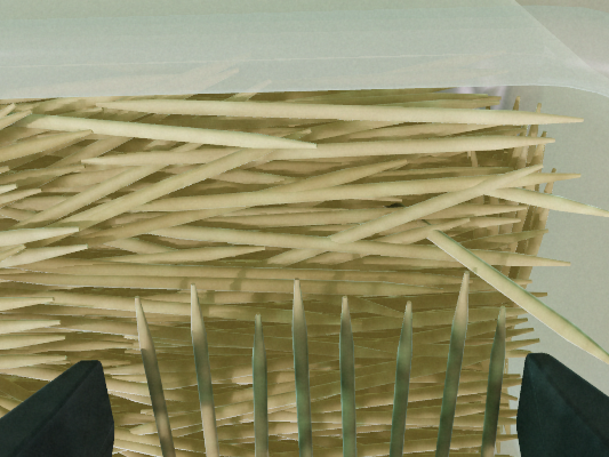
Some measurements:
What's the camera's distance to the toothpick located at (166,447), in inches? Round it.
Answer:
5
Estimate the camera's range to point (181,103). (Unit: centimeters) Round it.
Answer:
10
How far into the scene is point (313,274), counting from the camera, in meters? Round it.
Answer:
0.11
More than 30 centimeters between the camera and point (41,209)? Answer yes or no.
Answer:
no
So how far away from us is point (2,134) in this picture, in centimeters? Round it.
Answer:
11
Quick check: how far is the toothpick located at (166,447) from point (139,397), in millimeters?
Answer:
15
